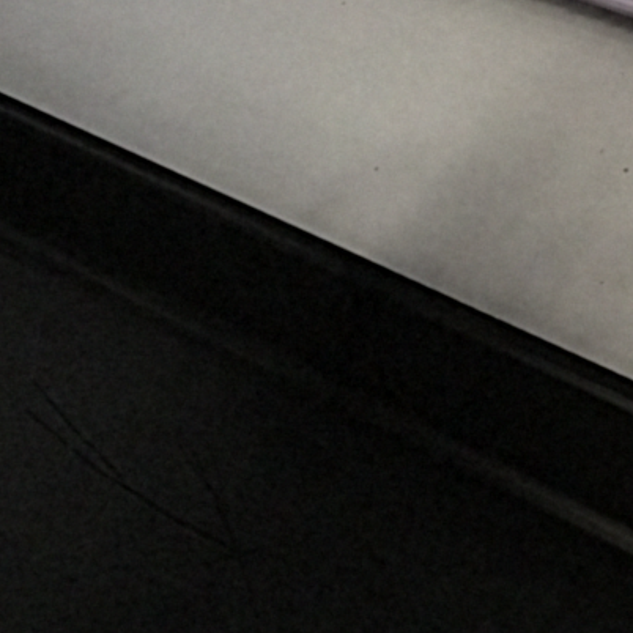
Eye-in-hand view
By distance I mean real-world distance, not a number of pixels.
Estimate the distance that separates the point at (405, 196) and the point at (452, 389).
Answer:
6.2 cm
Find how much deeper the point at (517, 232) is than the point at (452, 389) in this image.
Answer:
3.9 cm
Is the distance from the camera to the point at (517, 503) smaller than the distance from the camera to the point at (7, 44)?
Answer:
Yes
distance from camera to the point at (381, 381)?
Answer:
21.0 cm
